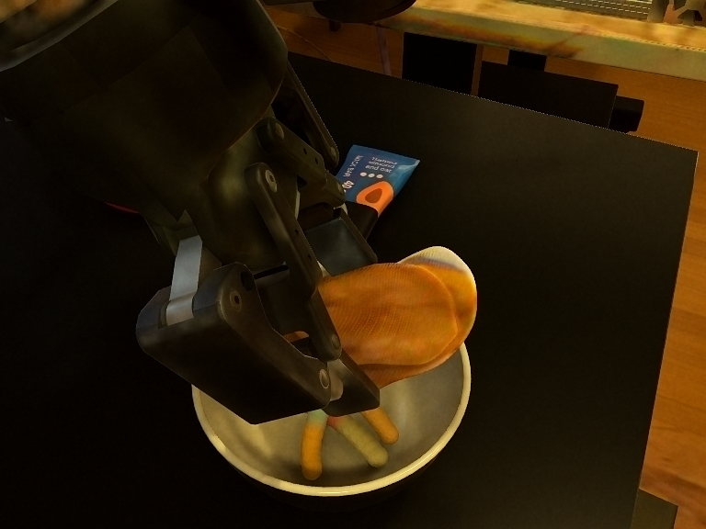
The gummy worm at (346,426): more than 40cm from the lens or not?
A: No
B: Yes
A: No
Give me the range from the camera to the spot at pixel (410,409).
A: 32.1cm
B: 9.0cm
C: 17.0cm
A: 32.1cm
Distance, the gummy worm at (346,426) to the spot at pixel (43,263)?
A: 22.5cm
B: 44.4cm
A: 22.5cm
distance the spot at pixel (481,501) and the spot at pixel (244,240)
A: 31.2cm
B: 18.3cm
B: 18.3cm
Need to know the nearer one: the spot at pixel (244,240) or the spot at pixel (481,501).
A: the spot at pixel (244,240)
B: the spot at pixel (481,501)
A: the spot at pixel (244,240)
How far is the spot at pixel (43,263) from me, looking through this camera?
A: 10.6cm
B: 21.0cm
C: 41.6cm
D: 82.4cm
C: 41.6cm
